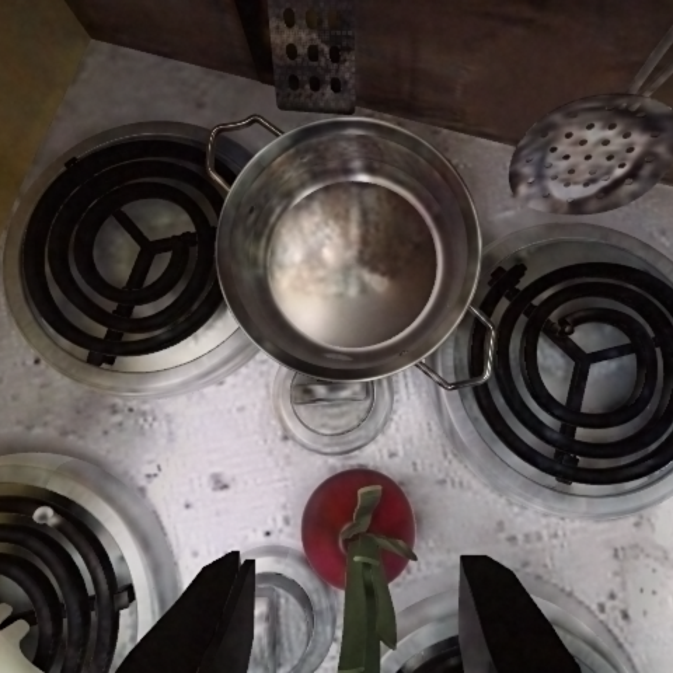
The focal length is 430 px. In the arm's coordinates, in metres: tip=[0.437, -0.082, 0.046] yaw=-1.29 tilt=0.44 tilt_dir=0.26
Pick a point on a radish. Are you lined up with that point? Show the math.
Radish: pixel (363, 522)
Spot straight below the gripper: (358, 533)
Offset right in the image ~ 0.002 m
Offset up in the image ~ 0.008 m
Image right, in the arm's axes = (cos(yaw), sin(yaw)) = (cos(-1.29), sin(-1.29)) = (0.277, -0.961)
Image up, in the arm's axes = (-sin(yaw), cos(yaw)) = (0.961, 0.277)
Move = offset right * image right + offset up * image up = 0.002 * (0.277, -0.961) + 0.008 * (0.961, 0.277) = (0.008, 0.000) m
Goal = tip + move = (0.437, -0.082) + (0.008, 0.000) = (0.445, -0.082) m
Distance to move = sqrt(0.008**2 + 0.000**2) = 0.008 m
Lined up (within 0.02 m)? 0.008 < 0.02, so yes
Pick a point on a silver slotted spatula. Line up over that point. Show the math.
Silver slotted spatula: pixel (323, 97)
Spot straight below the gripper: (358, 533)
Offset right in the image ~ -0.011 m
Offset up in the image ~ 0.152 m
Image right, in the arm's axes = (cos(yaw), sin(yaw)) = (cos(-1.29), sin(-1.29)) = (0.277, -0.961)
Image up, in the arm's axes = (-sin(yaw), cos(yaw)) = (0.961, 0.277)
Move = offset right * image right + offset up * image up = -0.011 * (0.277, -0.961) + 0.152 * (0.961, 0.277) = (0.143, 0.053) m
Goal = tip + move = (0.437, -0.082) + (0.143, 0.053) = (0.580, -0.029) m
Distance to move = sqrt(0.143**2 + 0.053**2) = 0.153 m
Lined up before moving (within 0.02 m)? 0.153 >= 0.02, so no
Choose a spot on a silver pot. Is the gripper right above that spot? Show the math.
Silver pot: pixel (401, 226)
Spot straight below the gripper: (358, 533)
Offset right in the image ~ 0.020 m
Offset up in the image ~ 0.126 m
Image right, in the arm's axes = (cos(yaw), sin(yaw)) = (cos(-1.29), sin(-1.29)) = (0.277, -0.961)
Image up, in the arm's axes = (-sin(yaw), cos(yaw)) = (0.961, 0.277)
Move = offset right * image right + offset up * image up = 0.020 * (0.277, -0.961) + 0.126 * (0.961, 0.277) = (0.127, 0.016) m
Goal = tip + move = (0.437, -0.082) + (0.127, 0.016) = (0.564, -0.066) m
Distance to move = sqrt(0.127**2 + 0.016**2) = 0.128 m
Lined up (within 0.02 m)? 0.128 >= 0.02, so no
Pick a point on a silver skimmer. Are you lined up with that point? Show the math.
Silver skimmer: pixel (659, 167)
Spot straight below the gripper: (358, 533)
Offset right in the image ~ 0.094 m
Offset up in the image ~ 0.120 m
Image right, in the arm's axes = (cos(yaw), sin(yaw)) = (cos(-1.29), sin(-1.29)) = (0.277, -0.961)
Image up, in the arm's axes = (-sin(yaw), cos(yaw)) = (0.961, 0.277)
Move = offset right * image right + offset up * image up = 0.094 * (0.277, -0.961) + 0.120 * (0.961, 0.277) = (0.141, -0.057) m
Goal = tip + move = (0.437, -0.082) + (0.141, -0.057) = (0.578, -0.139) m
Distance to move = sqrt(0.141**2 + (-0.057)**2) = 0.152 m
Lined up (within 0.02 m)? 0.152 >= 0.02, so no
